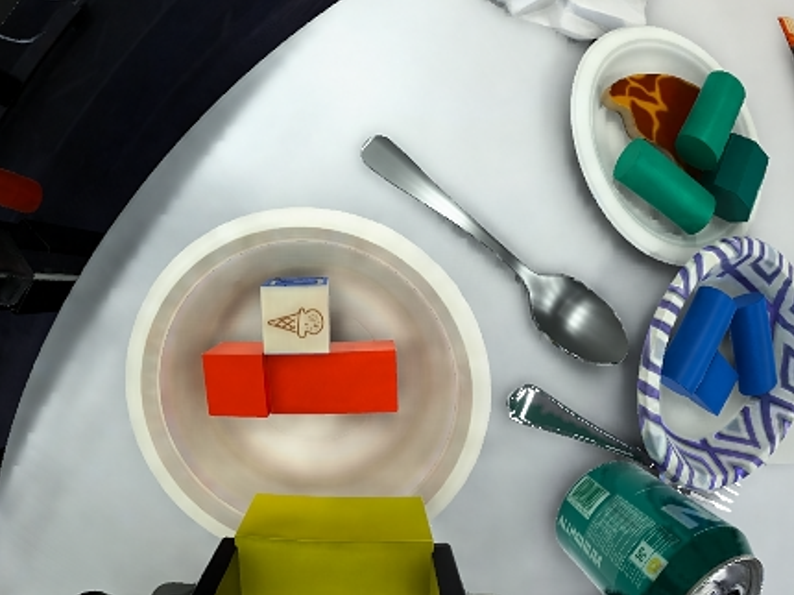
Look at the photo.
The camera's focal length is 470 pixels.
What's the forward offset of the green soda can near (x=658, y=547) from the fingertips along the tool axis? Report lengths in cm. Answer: Estimated 1.2 cm.
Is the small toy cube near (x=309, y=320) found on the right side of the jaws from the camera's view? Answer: nope
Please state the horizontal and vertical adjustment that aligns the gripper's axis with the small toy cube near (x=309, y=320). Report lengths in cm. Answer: You'd move 1.5 cm to the left and 7.4 cm up.
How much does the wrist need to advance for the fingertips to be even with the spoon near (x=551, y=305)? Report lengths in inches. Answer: Roughly 4.2 in ahead of the tips.
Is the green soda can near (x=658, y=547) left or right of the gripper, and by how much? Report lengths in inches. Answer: 5.2 in to the right, approximately.
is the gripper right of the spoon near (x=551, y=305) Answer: nope
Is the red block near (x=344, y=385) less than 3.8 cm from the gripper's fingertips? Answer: nope
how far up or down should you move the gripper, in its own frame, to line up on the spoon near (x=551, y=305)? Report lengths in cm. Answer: The gripper's vertical error to the spoon near (x=551, y=305), expressed in its own frame, is 7.7 cm up.
